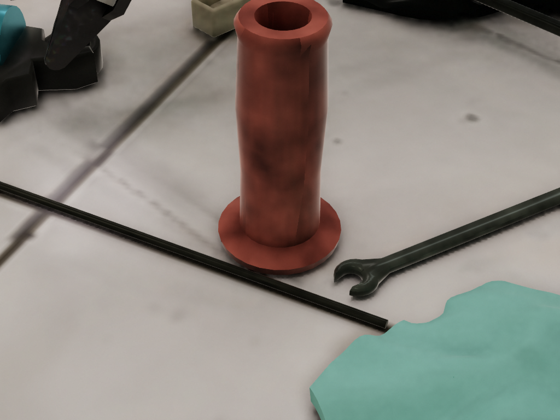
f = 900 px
Comparing the point at [183, 59] and the thin black rod at [118, 228], the more distant object is the point at [183, 59].
Comparing the red handlebar grip at [287, 87] and the dark wrench at [394, 262], the more distant object is the dark wrench.
Comparing the point at [524, 331] and the point at [244, 1], the more distant object is the point at [244, 1].
Comparing the point at [261, 56] and the point at [295, 212], the more distant object is the point at [295, 212].
The estimated depth of the point at [421, 287] from the camera is 11.8 inches.
